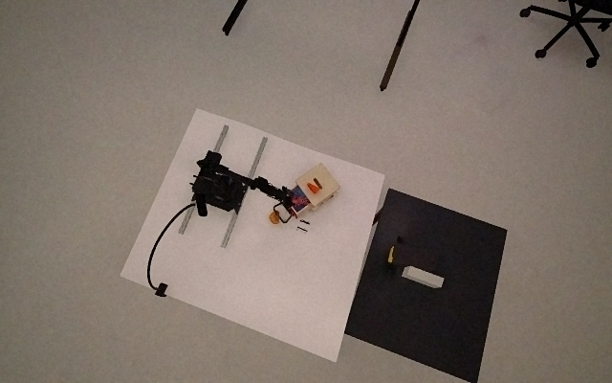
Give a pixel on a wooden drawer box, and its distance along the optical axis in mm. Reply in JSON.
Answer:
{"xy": [326, 185], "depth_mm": 1644}

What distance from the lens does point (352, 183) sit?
1769mm

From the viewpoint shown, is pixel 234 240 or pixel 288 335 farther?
pixel 234 240

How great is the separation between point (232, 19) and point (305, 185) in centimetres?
186.1

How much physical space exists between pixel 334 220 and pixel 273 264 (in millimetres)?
352

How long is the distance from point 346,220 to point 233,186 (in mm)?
552

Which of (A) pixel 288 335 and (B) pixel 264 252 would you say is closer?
(A) pixel 288 335

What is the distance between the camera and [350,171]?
1786mm

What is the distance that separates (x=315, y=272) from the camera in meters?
1.636

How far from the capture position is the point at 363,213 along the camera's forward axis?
5.662 ft

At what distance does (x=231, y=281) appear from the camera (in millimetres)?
1611

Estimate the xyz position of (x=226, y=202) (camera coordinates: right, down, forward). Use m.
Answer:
(-0.375, 0.052, 1.690)

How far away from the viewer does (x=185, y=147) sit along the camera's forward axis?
179.5cm

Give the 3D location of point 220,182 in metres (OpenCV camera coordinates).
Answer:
(-0.366, -0.039, 1.538)

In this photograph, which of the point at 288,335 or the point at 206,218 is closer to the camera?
the point at 288,335

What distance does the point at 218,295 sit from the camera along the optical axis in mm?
1592

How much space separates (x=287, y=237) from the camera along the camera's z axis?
1.678 metres

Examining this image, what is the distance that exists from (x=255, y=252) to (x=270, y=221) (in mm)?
157
